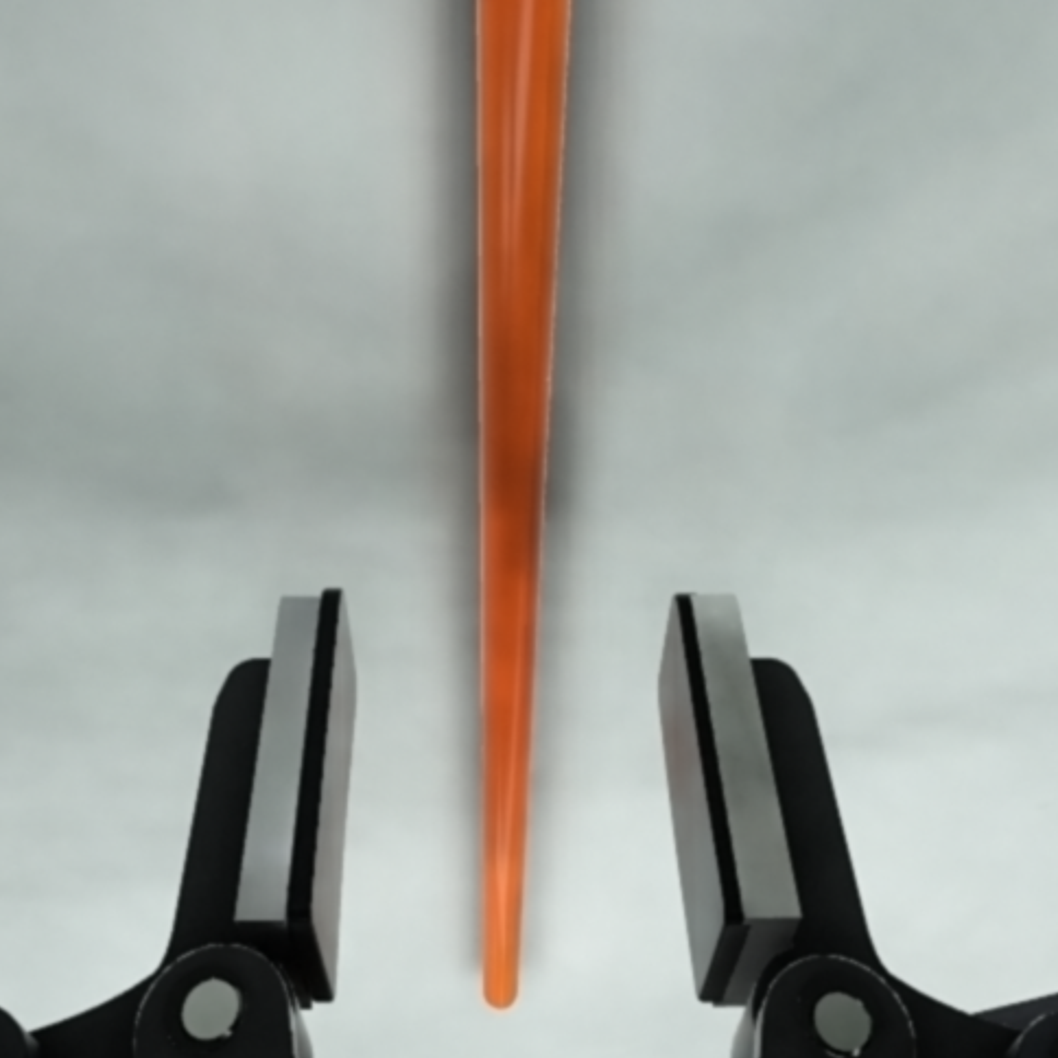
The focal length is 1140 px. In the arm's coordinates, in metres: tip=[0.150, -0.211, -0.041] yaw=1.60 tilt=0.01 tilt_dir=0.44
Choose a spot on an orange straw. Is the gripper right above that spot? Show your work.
Orange straw: at (512, 359)
Going straight down, the gripper lands at: (513, 533)
Offset right in the image ~ 0.000 m
Offset up in the image ~ 0.028 m
Image right, in the arm's axes = (cos(yaw), sin(yaw)) = (cos(1.60), sin(1.60)) = (-0.029, 1.000)
Image up, in the arm's axes = (-sin(yaw), cos(yaw)) = (-1.000, -0.029)
Move = offset right * image right + offset up * image up = 0.000 * (-0.029, 1.000) + 0.028 * (-1.000, -0.029) = (-0.028, -0.001) m
New position = tip + move = (0.150, -0.211) + (-0.028, -0.001) = (0.122, -0.212) m
Length of the move = sqrt((-0.028)**2 + (-0.001)**2) = 0.028 m
Lined up (within 0.02 m)? 0.028 >= 0.02, so no
